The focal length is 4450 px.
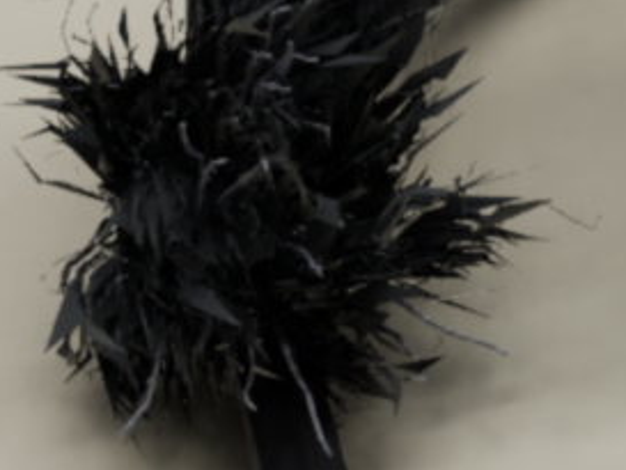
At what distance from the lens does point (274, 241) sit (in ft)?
1.22

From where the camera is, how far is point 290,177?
0.37 meters

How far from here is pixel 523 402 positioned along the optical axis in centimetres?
39.4

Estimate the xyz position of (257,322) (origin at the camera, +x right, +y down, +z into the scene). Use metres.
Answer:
(-0.005, 0.008, 0.387)

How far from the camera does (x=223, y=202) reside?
14.60 inches

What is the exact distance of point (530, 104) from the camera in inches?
16.80

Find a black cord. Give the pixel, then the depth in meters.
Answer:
(246, 196), 0.377 meters

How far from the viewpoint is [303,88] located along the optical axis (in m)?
0.37

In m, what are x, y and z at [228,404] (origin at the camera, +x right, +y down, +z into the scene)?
(-0.008, 0.015, 0.394)

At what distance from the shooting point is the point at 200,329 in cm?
36.9

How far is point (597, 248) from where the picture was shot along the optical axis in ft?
1.34
